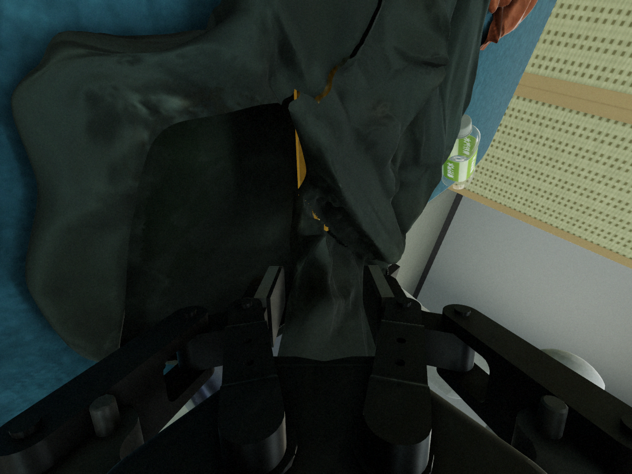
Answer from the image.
<question>From where the camera is, is the spot at (598, 227) the more distant one compared to the spot at (19, 212)? Answer yes or no.</question>
<answer>yes</answer>
<question>Can you tell me which is farther away, the spot at (163, 441) or the spot at (630, 180)?</question>
<answer>spot at (630, 180)</answer>
<question>please estimate depth for the spot at (36, 35)
I need it in millimeters. Leave out the unit.</question>
<answer>125</answer>
<question>What distance separates the spot at (355, 130) from the camera? I need it in millimeters. Leave out the unit.</question>
<answer>205</answer>
<question>How far back from the lens is the spot at (594, 458)? I need it in millimeters. Leave out the unit.</question>
<answer>63</answer>
<question>How far is the spot at (594, 458) located from the spot at (630, 180)? I need it in millimeters. Leave out the unit.</question>
<answer>1264</answer>
<question>If I drew a straight line from the spot at (36, 35) to the spot at (163, 441), how long would it be? I need it in millimeters. Leave out the unit.</question>
<answer>160</answer>
